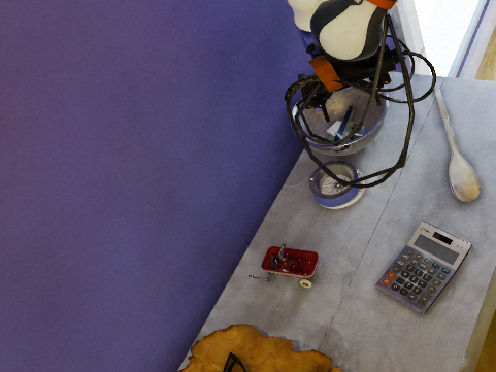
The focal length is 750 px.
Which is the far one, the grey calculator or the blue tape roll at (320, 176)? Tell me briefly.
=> The blue tape roll, by depth.
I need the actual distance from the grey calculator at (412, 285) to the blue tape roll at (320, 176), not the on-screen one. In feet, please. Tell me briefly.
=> roughly 1ft
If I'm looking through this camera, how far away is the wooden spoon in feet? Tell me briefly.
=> 4ft or so.
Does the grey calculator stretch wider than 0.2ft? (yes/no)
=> yes
